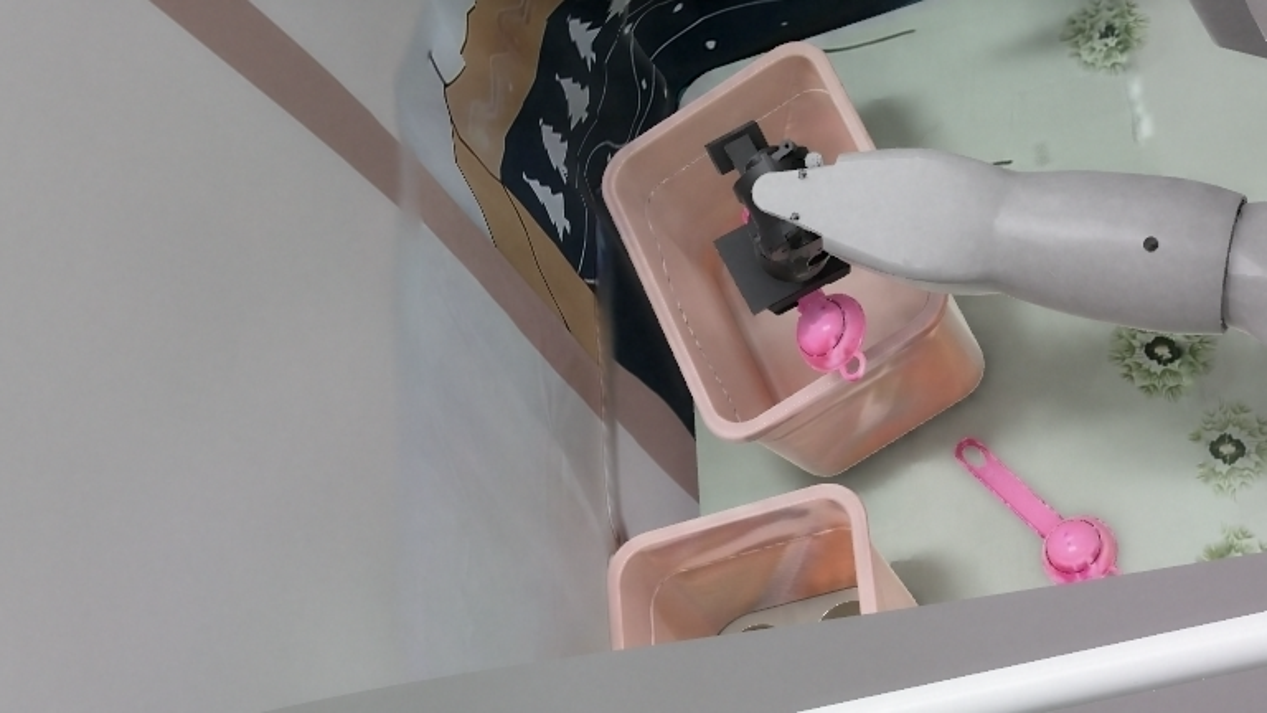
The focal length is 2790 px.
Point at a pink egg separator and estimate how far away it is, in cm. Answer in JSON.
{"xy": [830, 339], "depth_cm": 212.4}
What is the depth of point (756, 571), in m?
2.253
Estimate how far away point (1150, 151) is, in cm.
234.9
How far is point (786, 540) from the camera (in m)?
2.214
